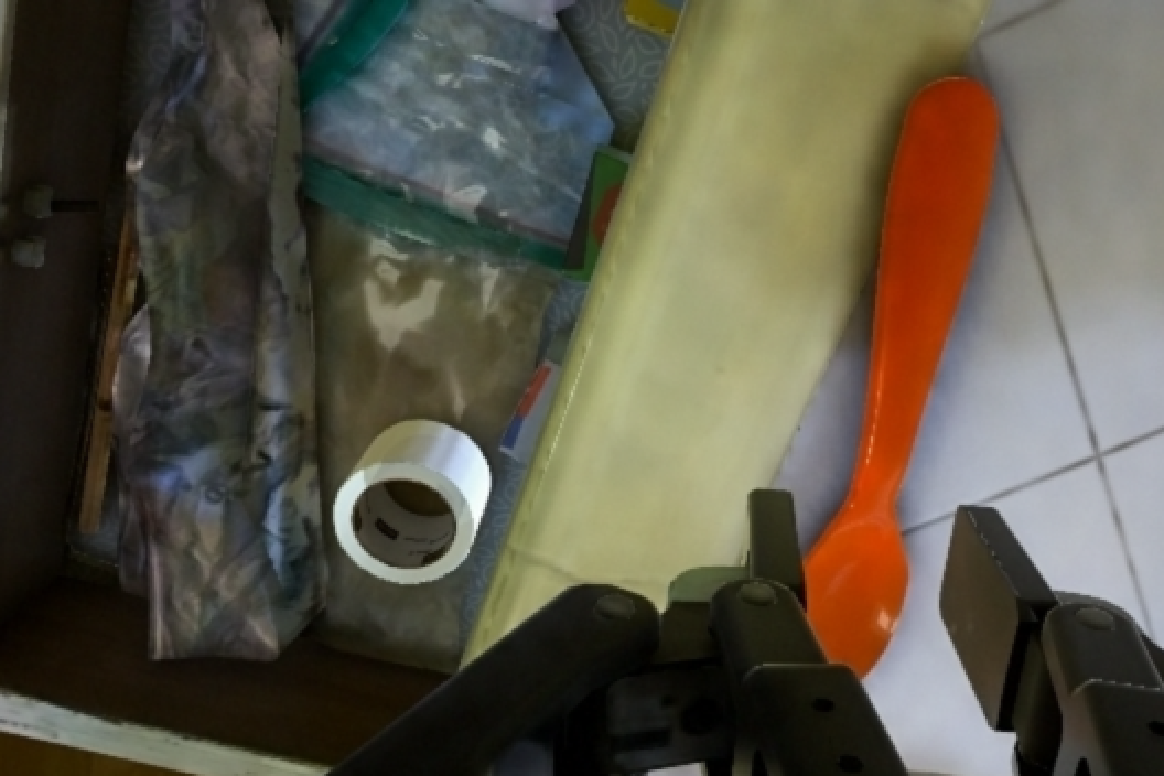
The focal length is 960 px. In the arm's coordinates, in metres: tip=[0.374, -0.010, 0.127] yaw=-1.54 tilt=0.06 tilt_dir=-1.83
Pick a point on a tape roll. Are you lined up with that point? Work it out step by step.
Tape roll: at (367, 534)
Going straight down, the gripper lands at: (805, 410)
Gap right in the picture ≈ -0.155 m
Gap up in the picture ≈ -0.120 m
Picture right, in the arm's axes = (cos(yaw), sin(yaw)) = (cos(-1.54), sin(-1.54)) = (0.031, -1.000)
Picture up, in the arm's axes = (-sin(yaw), cos(yaw)) = (1.000, 0.031)
Move = gap right × picture right + gap up × picture up = -0.155 × (0.031, -1.000) + (-0.120) × (1.000, 0.031) = (-0.125, 0.151) m
Target = tip + move = (0.374, -0.010) + (-0.125, 0.151) = (0.249, 0.141) m
Length of the move = √((-0.125)² + 0.151²) = 0.196 m
Lined up (within 0.02 m)? 0.196 ≥ 0.02, so no
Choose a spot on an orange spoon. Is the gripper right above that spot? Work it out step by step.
Orange spoon: at (951, 135)
Going straight down, the gripper lands at: (805, 410)
Gap right in the picture ≈ 0.023 m
Gap up in the picture ≈ 0.067 m
Picture right, in the arm's axes = (cos(yaw), sin(yaw)) = (cos(-1.54), sin(-1.54)) = (0.031, -1.000)
Picture up, in the arm's axes = (-sin(yaw), cos(yaw)) = (1.000, 0.031)
Move = gap right × picture right + gap up × picture up = 0.023 × (0.031, -1.000) + 0.067 × (1.000, 0.031) = (0.068, -0.021) m
Target = tip + move = (0.374, -0.010) + (0.068, -0.021) = (0.442, -0.031) m
Length of the move = √(0.068² + (-0.021)²) = 0.071 m
Lined up (within 0.02 m)? 0.071 ≥ 0.02, so no
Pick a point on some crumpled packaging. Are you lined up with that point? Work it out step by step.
Crumpled packaging: at (192, 428)
Going straight down, the gripper lands at: (805, 410)
Gap right in the picture ≈ -0.220 m
Gap up in the picture ≈ -0.075 m
Picture right, in the arm's axes = (cos(yaw), sin(yaw)) = (cos(-1.54), sin(-1.54)) = (0.031, -1.000)
Picture up, in the arm's axes = (-sin(yaw), cos(yaw)) = (1.000, 0.031)
Move = gap right × picture right + gap up × picture up = -0.220 × (0.031, -1.000) + (-0.075) × (1.000, 0.031) = (-0.082, 0.218) m
Target = tip + move = (0.374, -0.010) + (-0.082, 0.218) = (0.292, 0.208) m
Length of the move = √((-0.082)² + 0.218²) = 0.233 m
Lined up (within 0.02 m)? 0.233 ≥ 0.02, so no
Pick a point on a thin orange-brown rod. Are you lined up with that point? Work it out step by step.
Thin orange-brown rod: at (117, 311)
Going straight down, the gripper lands at: (805, 410)
Gap right in the picture ≈ -0.258 m
Gap up in the picture ≈ -0.037 m (measured in the arm's xy plane; from this camera angle, the point appears above the landing spot)
Picture right, in the arm's axes = (cos(yaw), sin(yaw)) = (cos(-1.54), sin(-1.54)) = (0.031, -1.000)
Picture up, in the arm's axes = (-sin(yaw), cos(yaw)) = (1.000, 0.031)
Move = gap right × picture right + gap up × picture up = -0.258 × (0.031, -1.000) + (-0.037) × (1.000, 0.031) = (-0.045, 0.257) m
Target = tip + move = (0.374, -0.010) + (-0.045, 0.257) = (0.329, 0.247) m
Length of the move = √((-0.045)² + 0.257²) = 0.261 m
Lined up (within 0.02 m)? 0.261 ≥ 0.02, so no
